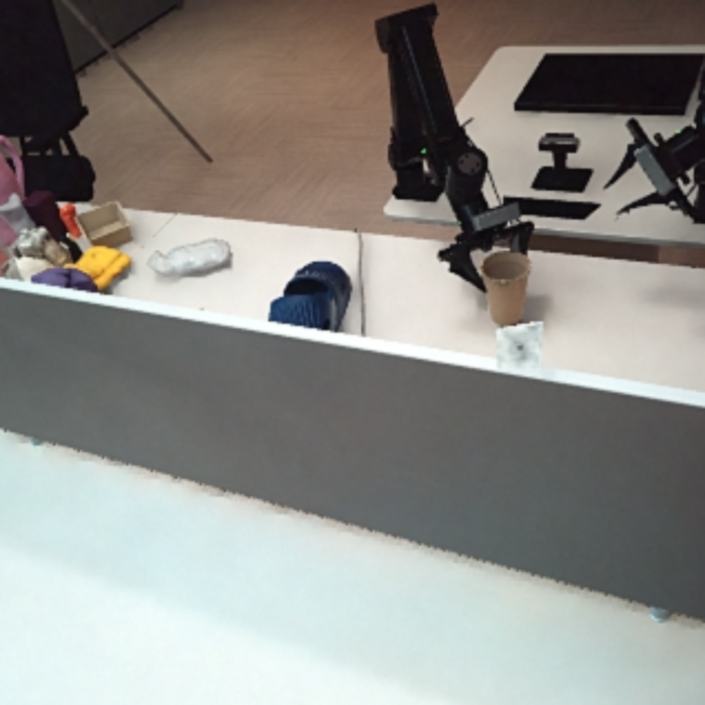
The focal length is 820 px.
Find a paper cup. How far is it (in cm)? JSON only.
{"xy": [508, 289], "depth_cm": 130.8}
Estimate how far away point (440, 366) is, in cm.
83.4
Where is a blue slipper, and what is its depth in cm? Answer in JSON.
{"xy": [333, 273], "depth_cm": 150.4}
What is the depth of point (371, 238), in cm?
166.3
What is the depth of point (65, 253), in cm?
176.5
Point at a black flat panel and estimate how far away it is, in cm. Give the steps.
Position in the image: (644, 76)
Endpoints: (525, 84), (696, 84)
Size in pixels = 696 - 525 = 171 px
Physical size ≈ 38.0 cm
Distance from the camera = focal length · physical size / size in pixels = 820 · 38.0 / 171 = 182.2 cm
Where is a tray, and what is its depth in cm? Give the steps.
Position in the image: (111, 220)
Endpoints: (82, 237), (128, 218)
Size in pixels = √((128 - 82)² + (237 - 218)²) = 50 px
Physical size ≈ 11.0 cm
Distance from the camera = focal length · physical size / size in pixels = 820 · 11.0 / 50 = 180.4 cm
